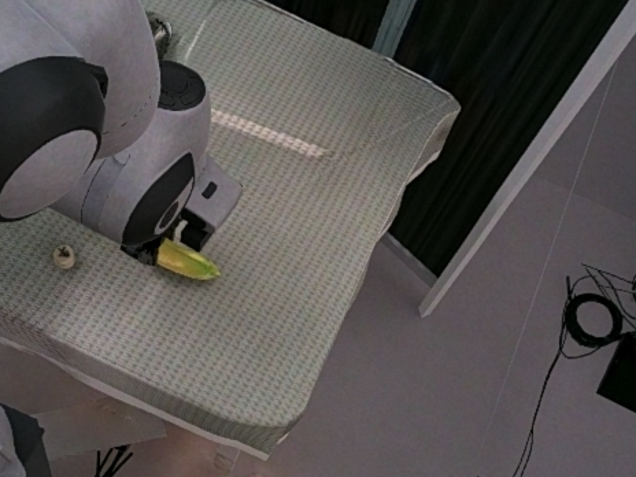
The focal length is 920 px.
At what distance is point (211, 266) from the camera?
117.6cm

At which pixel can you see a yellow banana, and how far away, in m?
(192, 267), 1.167 m

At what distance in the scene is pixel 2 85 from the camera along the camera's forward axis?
0.467 metres

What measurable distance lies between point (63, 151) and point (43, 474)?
2.896ft

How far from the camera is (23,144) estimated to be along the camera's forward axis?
0.470 meters

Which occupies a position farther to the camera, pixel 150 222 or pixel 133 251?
pixel 133 251

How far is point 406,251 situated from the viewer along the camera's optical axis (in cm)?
197.6

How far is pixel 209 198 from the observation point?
3.299 feet

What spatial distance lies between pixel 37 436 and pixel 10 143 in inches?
26.63

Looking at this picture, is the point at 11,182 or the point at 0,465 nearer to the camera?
the point at 11,182

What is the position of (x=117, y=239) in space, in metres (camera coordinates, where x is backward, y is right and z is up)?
(-0.889, -0.193, -0.001)

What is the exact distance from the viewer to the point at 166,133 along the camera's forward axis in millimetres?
877

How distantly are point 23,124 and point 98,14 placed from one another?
0.125 m

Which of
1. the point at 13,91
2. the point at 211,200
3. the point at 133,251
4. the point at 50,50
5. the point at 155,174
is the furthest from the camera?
the point at 133,251

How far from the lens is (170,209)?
90.0 centimetres

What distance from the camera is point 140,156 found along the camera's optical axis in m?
0.871

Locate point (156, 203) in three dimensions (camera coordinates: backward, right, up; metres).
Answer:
(-0.875, -0.152, 0.033)
